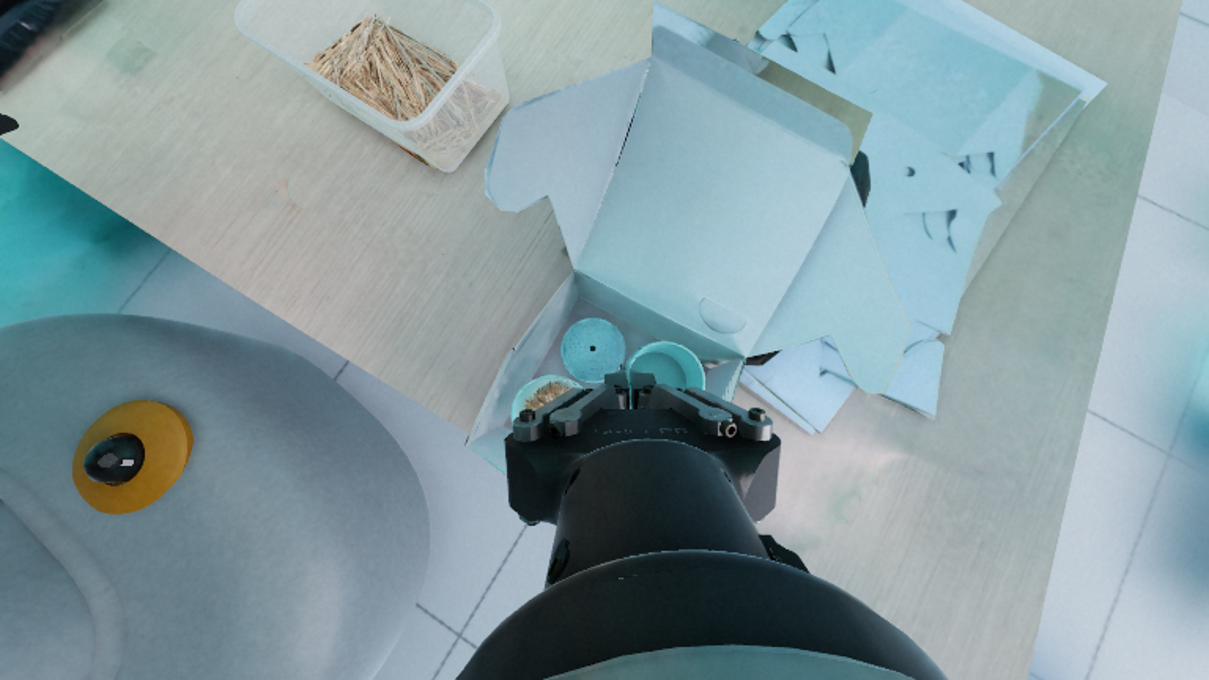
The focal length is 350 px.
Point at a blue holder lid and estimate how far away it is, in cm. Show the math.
Location: (597, 351)
Opposite edges: (592, 317), (592, 382)
Size in pixels = 382 - 317 = 65 px
Physical size ≈ 5.0 cm
Distance from the camera = focal length × physical size / size in pixels = 350 × 5.0 / 65 = 26.9 cm
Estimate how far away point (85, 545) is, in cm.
29.1
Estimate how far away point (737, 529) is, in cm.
6.4
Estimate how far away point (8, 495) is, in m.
0.293
